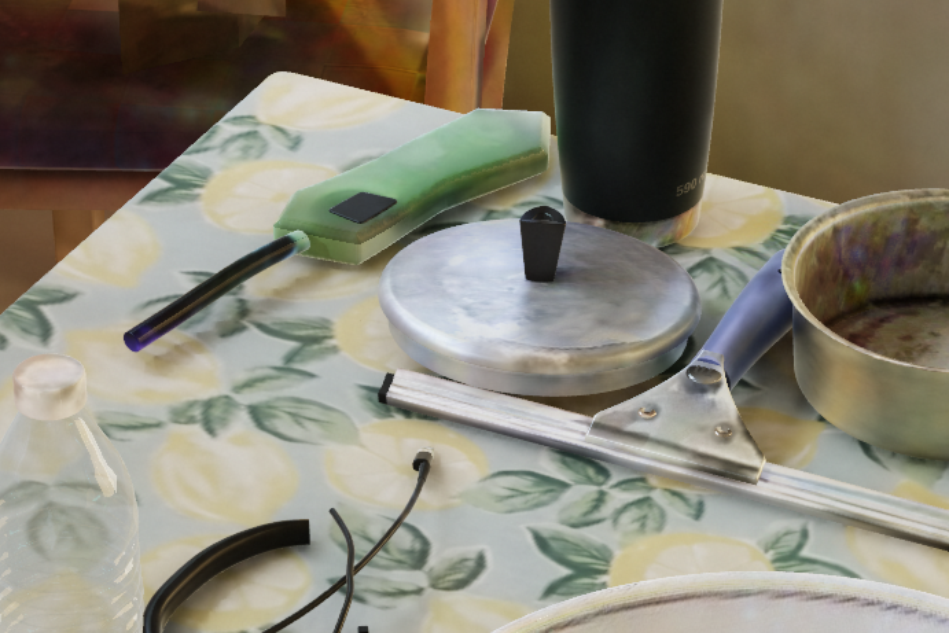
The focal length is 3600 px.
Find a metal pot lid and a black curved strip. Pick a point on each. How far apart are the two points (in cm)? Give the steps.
Metal pot lid: pixel (570, 293), depth ≈ 173.2 cm
Black curved strip: pixel (219, 560), depth ≈ 159.0 cm
Difference across the image ≈ 20.0 cm
Depth difference = 173.2 - 159.0 = 14.2 cm
Distance = √(difference across the image² + depth difference²) = √(20.0² + 14.2²) = 24.5 cm
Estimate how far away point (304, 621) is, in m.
1.57
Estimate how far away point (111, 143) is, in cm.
265.5
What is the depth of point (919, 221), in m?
1.77
